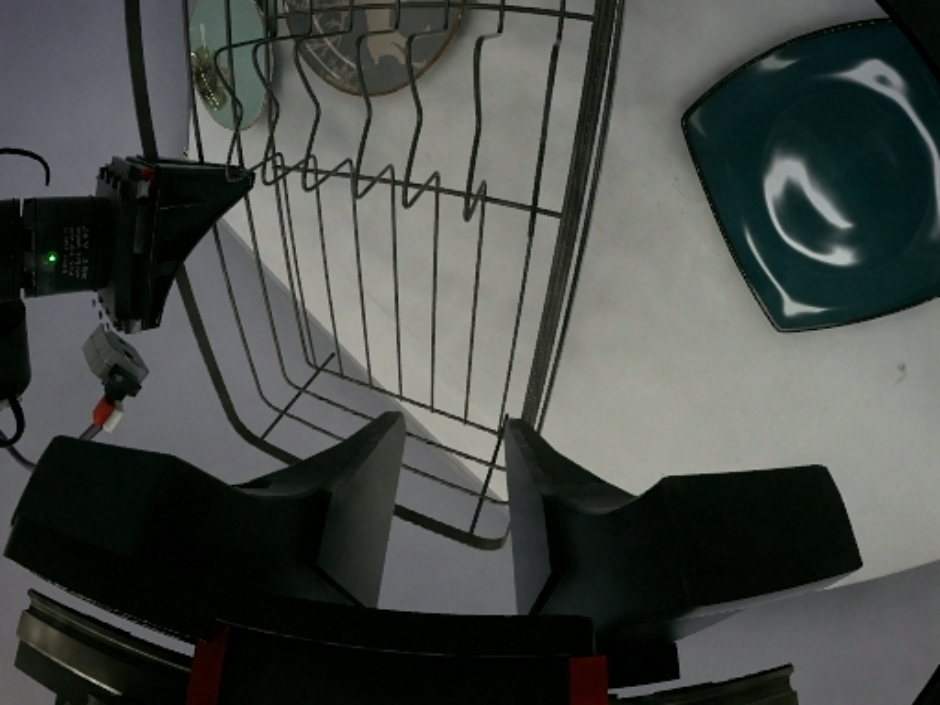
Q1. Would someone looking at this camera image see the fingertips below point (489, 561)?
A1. nope

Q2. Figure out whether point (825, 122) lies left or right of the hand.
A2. right

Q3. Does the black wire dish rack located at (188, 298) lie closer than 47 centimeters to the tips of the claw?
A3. yep

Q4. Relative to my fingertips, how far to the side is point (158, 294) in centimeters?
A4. 19.3 centimeters to the left

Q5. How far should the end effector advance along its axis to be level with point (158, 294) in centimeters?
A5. 9.9 centimeters

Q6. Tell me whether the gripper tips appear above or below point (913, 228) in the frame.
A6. below

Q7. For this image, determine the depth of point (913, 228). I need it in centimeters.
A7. 19.0 centimeters

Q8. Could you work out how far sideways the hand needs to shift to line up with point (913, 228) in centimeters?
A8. 28.6 centimeters to the right

